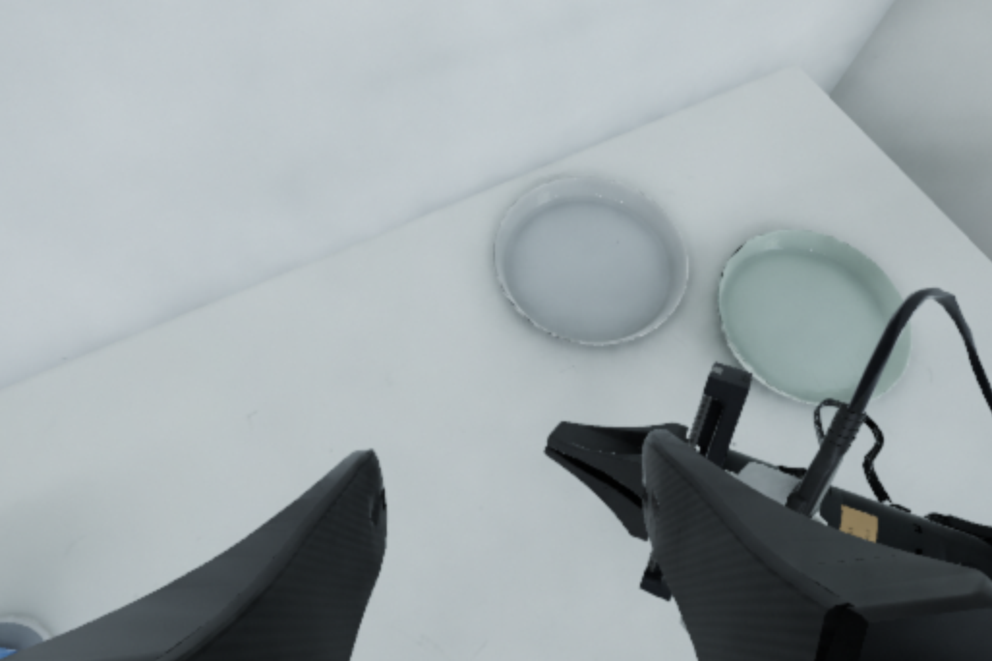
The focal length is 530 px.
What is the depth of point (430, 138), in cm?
44.9
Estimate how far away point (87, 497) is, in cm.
40.6
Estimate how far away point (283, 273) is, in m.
0.49
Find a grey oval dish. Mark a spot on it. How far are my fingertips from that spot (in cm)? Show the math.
Where the fingertips would meet: pixel (514, 477), depth ≈ 12.3 cm
Grey oval dish: pixel (617, 259), depth ≈ 52.0 cm
Ahead = object depth − fingertip depth = 52.0 − 12.3 = 39.7 cm
Right of the fingertips ≈ 8.0 cm
Down from the fingertips ≈ -12.2 cm
Total distance = √(ahead² + right² + down²) = √(39.7² + 8.0² + (-12.2)²) = 42.3 cm
